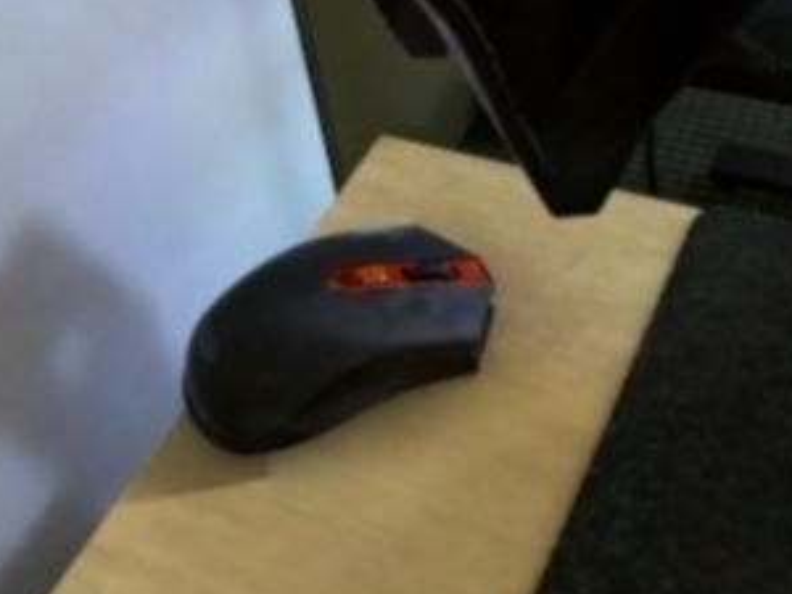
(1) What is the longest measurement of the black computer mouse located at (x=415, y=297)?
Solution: Approximately 115 mm
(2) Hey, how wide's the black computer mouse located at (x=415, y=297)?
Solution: Approximately 63 mm
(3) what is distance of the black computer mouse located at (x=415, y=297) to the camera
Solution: Approximately 286 mm
